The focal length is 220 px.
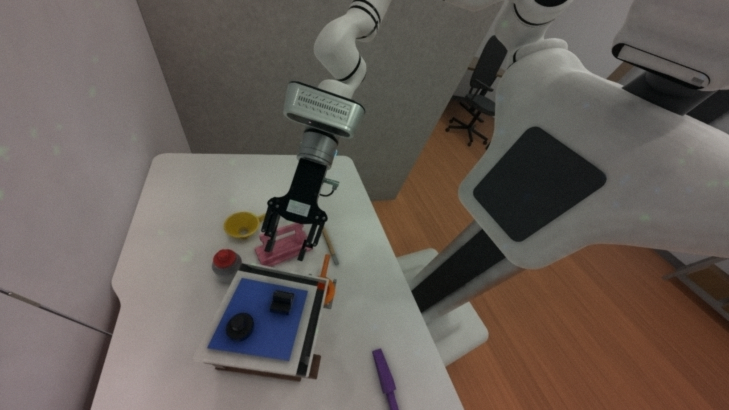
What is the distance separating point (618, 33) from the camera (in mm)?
219

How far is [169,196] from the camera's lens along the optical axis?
560 millimetres

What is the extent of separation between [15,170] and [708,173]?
0.768 m

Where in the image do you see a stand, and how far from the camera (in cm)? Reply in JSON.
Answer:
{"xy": [256, 366], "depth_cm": 28.8}

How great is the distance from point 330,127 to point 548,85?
12.17 inches

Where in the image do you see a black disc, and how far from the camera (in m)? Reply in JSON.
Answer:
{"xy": [242, 325], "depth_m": 0.278}

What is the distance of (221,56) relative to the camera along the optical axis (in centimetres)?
80.1

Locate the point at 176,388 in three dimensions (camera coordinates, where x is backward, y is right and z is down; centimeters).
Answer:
(-35.2, -29.7, 29.1)

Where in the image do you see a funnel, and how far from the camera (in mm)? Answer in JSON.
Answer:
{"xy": [237, 225], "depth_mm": 533}

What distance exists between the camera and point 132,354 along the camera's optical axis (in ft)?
1.191

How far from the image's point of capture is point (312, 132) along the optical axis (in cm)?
33.6

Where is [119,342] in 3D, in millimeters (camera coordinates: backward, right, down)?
(-368, -406, 228)

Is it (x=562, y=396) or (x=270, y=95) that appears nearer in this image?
(x=270, y=95)

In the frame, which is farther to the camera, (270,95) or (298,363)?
(270,95)

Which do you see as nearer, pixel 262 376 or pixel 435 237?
pixel 262 376

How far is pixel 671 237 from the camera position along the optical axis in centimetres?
24.6

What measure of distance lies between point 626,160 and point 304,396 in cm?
57.0

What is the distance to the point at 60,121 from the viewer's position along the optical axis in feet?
1.119

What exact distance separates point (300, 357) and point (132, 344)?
303 millimetres

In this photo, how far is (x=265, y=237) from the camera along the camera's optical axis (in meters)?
0.491

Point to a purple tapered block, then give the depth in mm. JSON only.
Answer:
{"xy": [382, 372], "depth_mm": 426}
